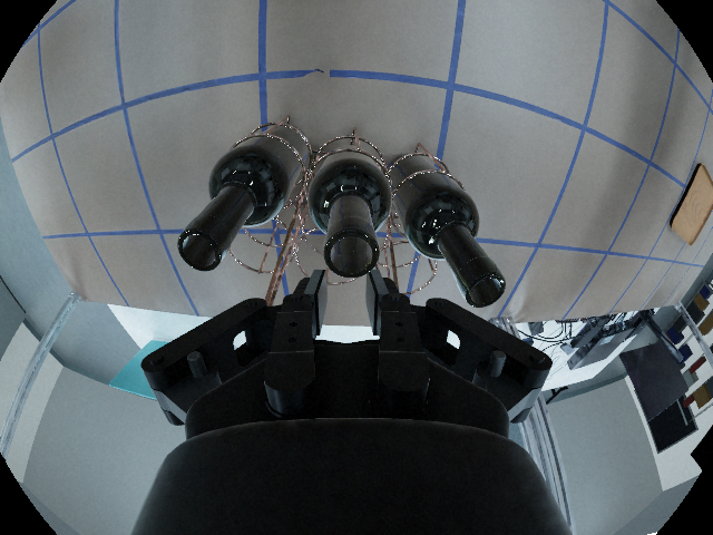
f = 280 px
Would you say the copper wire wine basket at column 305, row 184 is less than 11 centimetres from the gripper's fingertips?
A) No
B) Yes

A) No

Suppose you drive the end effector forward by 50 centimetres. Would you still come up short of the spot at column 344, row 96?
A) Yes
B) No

B) No

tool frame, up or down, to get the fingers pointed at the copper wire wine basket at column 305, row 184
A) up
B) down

A) up

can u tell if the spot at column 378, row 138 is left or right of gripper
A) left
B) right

B) right

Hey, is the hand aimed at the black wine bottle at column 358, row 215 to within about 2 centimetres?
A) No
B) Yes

A) No

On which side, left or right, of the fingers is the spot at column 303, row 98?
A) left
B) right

A) left

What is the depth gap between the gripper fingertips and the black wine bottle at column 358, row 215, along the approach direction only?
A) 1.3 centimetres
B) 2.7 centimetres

A) 1.3 centimetres

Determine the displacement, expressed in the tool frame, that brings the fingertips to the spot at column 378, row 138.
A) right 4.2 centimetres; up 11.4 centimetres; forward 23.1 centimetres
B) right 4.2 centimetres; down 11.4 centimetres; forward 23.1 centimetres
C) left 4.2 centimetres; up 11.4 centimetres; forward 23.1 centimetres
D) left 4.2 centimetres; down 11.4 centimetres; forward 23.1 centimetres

A) right 4.2 centimetres; up 11.4 centimetres; forward 23.1 centimetres

